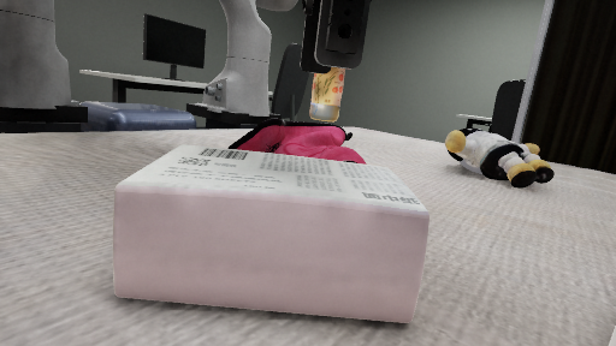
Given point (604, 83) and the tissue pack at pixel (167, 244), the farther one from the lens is point (604, 83).
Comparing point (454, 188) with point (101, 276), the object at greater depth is point (454, 188).
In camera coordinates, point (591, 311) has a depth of 20.6 centimetres.
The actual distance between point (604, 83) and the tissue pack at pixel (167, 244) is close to 112.9 centimetres.
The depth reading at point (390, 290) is 16.5 centimetres.
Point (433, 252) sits 26.2 centimetres from the camera.
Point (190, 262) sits 15.9 centimetres from the camera.
